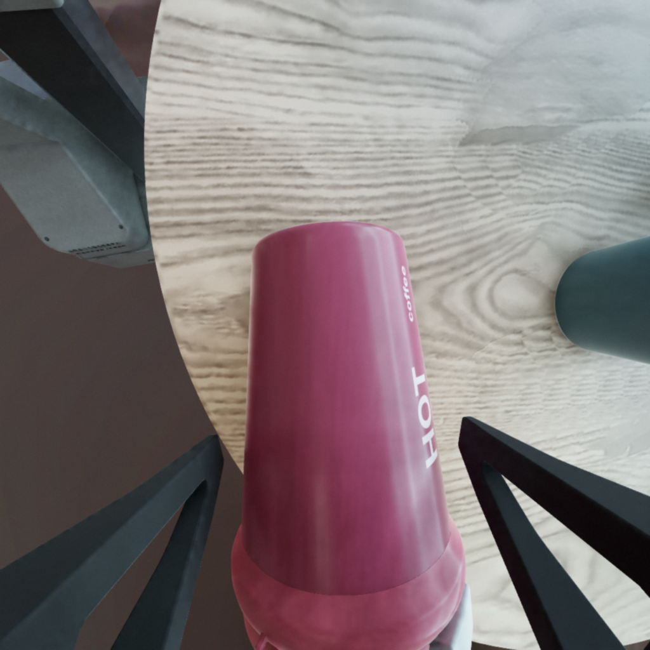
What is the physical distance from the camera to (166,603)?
7.6 cm

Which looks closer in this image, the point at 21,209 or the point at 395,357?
the point at 395,357

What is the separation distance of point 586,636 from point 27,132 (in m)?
0.986

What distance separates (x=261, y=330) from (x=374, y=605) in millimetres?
83

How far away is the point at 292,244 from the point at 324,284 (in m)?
0.017

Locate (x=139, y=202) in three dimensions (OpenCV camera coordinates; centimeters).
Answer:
(-56.3, -37.0, 88.5)

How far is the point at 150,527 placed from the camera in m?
0.067

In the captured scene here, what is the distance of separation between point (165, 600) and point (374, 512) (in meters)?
0.059

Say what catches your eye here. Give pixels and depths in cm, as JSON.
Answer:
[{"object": "pink cup", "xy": [371, 434], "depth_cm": 8.5}]

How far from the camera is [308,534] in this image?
0.269 ft

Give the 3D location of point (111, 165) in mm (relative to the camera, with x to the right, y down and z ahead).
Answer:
(-565, -422, 772)

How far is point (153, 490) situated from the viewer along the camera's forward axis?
0.071 metres

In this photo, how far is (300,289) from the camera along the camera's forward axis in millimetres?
91

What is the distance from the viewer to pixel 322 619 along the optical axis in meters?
0.077

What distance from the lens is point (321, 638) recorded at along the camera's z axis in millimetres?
75

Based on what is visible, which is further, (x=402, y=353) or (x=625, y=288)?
(x=625, y=288)

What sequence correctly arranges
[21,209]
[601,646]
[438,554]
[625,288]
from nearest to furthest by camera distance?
[601,646] < [438,554] < [625,288] < [21,209]

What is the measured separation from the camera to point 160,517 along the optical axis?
71 millimetres
